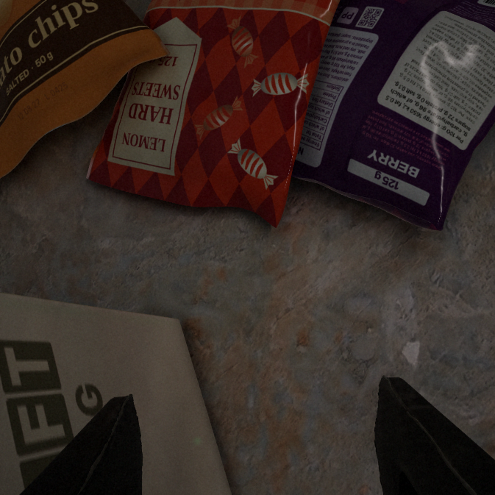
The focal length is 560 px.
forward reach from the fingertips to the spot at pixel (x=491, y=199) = 18 cm
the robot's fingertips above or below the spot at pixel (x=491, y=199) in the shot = below
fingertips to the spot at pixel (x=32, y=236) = 30 cm
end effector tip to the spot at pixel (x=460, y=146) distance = 21 cm
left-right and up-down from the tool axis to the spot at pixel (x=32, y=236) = left by 14 cm, down by 9 cm
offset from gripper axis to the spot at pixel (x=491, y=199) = right by 12 cm, down by 4 cm
